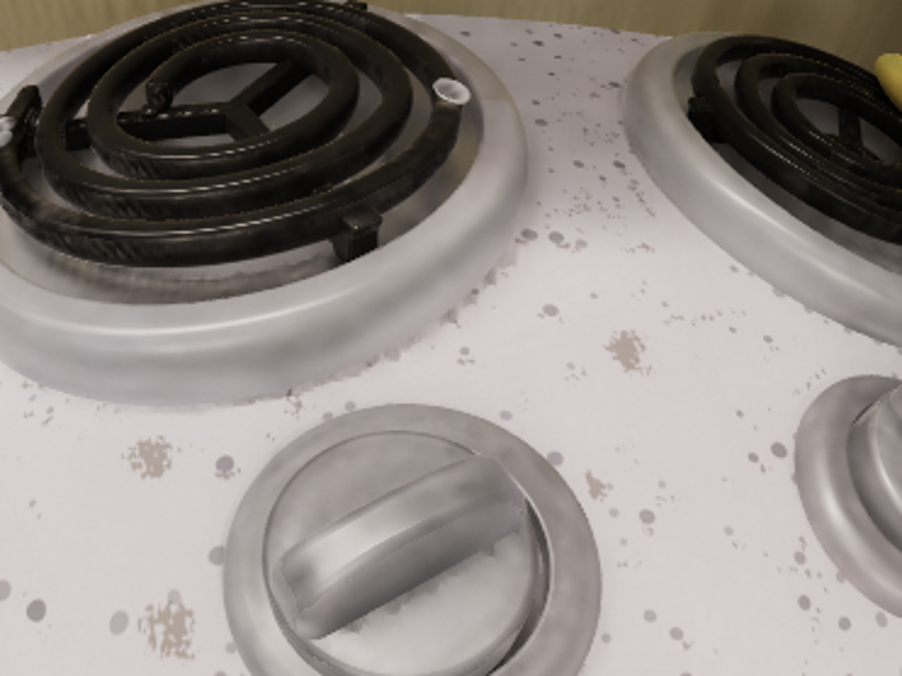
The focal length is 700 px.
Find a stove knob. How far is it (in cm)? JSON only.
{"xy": [453, 533], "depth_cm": 8.1}
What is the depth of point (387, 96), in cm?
12.7
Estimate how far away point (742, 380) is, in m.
0.131
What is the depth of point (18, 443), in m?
0.092
